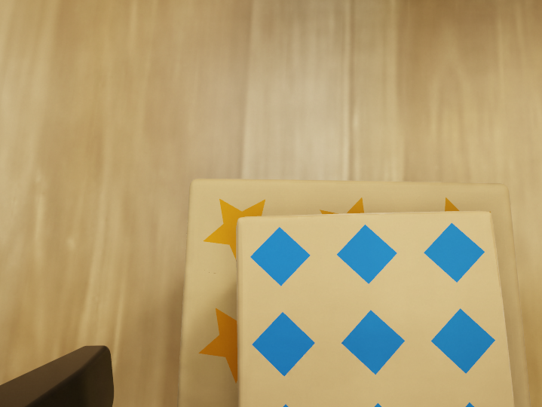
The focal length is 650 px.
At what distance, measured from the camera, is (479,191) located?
0.10 metres

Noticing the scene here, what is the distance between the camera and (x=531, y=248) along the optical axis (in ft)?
0.52

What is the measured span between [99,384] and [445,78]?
0.383 feet

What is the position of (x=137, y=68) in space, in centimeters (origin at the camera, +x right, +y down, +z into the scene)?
(-3.6, -3.6, 17.3)

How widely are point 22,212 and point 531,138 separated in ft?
0.43

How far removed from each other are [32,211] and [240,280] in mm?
107

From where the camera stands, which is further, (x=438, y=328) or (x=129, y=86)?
(x=129, y=86)

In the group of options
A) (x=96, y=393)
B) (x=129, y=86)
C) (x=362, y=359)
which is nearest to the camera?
(x=362, y=359)

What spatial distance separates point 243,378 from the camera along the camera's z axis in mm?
70

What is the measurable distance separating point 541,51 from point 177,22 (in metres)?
0.10

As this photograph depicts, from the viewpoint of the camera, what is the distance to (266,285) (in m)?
0.07

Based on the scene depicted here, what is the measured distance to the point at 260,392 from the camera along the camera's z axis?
69 millimetres

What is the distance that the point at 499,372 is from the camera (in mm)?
69

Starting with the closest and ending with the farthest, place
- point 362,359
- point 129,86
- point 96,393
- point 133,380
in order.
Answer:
point 362,359
point 96,393
point 133,380
point 129,86

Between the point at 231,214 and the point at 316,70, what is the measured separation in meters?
0.08

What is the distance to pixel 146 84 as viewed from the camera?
0.564 feet

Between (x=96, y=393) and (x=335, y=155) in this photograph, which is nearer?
(x=96, y=393)

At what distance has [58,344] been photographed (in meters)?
0.15

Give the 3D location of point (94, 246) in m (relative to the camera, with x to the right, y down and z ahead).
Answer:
(-0.044, 0.011, 0.161)

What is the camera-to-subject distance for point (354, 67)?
17.2 centimetres

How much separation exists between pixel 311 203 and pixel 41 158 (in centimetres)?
9.1

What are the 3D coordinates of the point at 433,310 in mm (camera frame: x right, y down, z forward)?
(18, 12, 71)

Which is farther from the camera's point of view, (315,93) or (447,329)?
(315,93)
